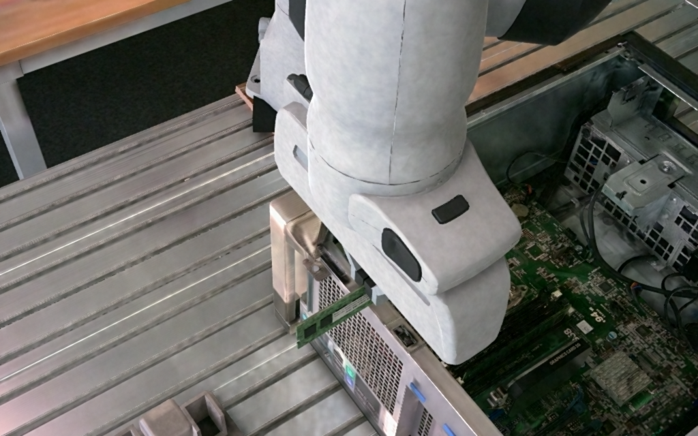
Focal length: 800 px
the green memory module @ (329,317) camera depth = 560 mm
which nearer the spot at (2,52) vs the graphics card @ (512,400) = The graphics card @ (512,400)
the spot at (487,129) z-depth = 809 mm
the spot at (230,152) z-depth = 956 mm
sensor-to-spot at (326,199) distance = 447 mm
